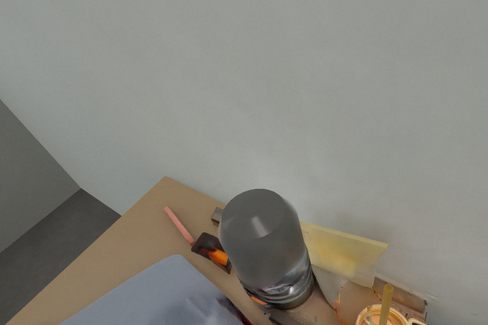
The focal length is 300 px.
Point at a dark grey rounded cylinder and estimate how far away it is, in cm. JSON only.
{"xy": [269, 256], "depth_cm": 35.8}
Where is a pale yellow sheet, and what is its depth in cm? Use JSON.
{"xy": [346, 250], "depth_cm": 41.0}
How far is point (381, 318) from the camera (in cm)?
34.4
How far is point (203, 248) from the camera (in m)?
0.523
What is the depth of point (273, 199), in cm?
37.4
